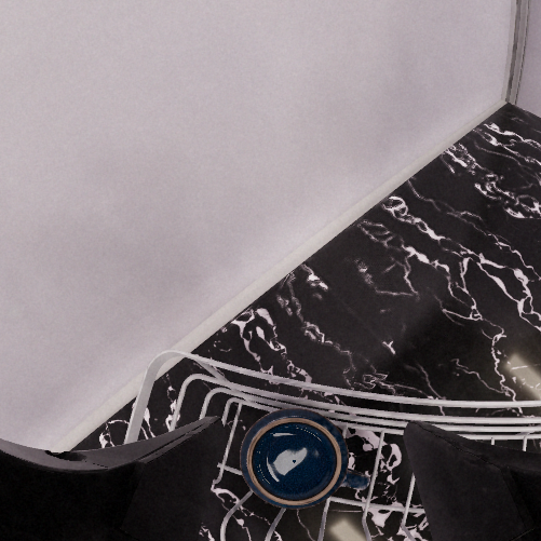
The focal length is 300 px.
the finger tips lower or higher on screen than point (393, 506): higher
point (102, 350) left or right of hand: left
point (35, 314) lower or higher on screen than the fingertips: higher
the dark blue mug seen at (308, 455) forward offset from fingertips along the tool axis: 1.1 cm
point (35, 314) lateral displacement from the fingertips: 24.3 cm left
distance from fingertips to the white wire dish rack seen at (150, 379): 12.3 cm
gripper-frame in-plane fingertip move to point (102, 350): 22.3 cm left, then 9.2 cm down
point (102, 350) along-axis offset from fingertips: 12.3 cm
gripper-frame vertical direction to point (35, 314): down
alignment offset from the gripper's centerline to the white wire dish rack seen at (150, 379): 10.6 cm left, then 3.9 cm down
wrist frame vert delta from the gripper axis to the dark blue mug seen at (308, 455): 5.0 cm down
